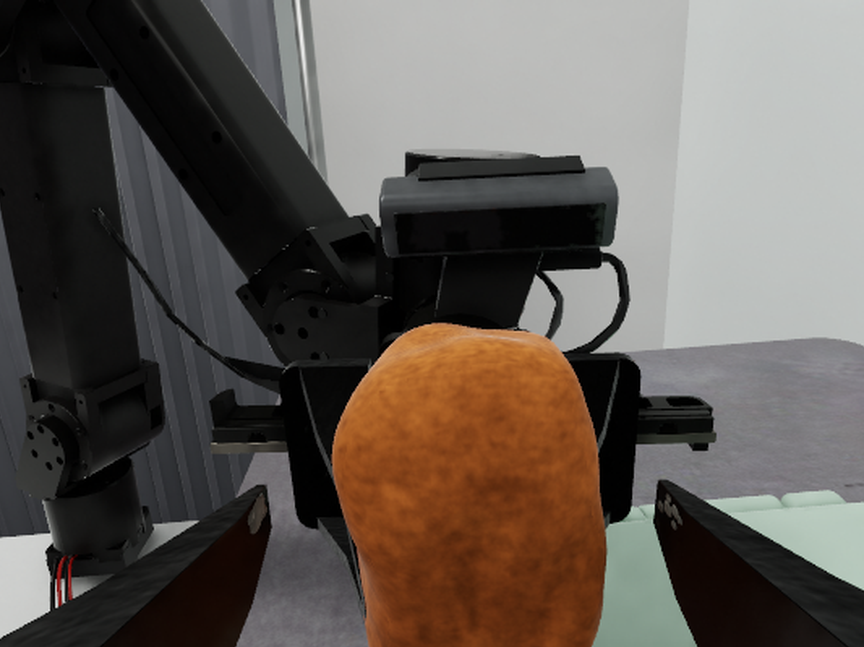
Follow the gripper's pointing line: does it get within 1 in of pixel 707,437? (Y/N)
Answer:
N.
Relative to the hand, does pixel 60,25 fall on the left or right?
Answer:
Left.
How much further along its pointing direction must the tool tip go to reach the level of pixel 707,437?
Answer:
3.2 in.
